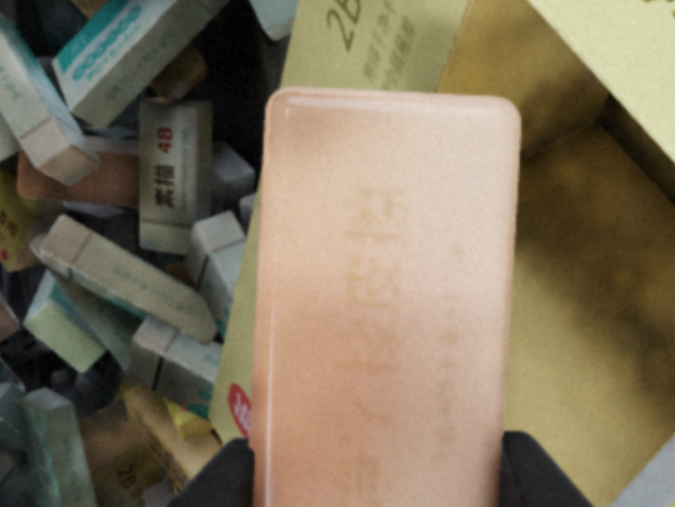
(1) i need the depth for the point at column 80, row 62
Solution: The distance between the lens and the point at column 80, row 62 is 29.2 cm.
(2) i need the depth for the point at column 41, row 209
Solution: The distance between the lens and the point at column 41, row 209 is 35.3 cm.
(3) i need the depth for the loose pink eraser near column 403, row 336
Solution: The distance between the lens and the loose pink eraser near column 403, row 336 is 10.6 cm.
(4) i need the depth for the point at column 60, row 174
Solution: The distance between the lens and the point at column 60, row 174 is 31.2 cm.
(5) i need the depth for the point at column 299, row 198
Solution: The distance between the lens and the point at column 299, row 198 is 10.6 cm.
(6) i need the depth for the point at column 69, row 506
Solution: The distance between the lens and the point at column 69, row 506 is 37.2 cm.
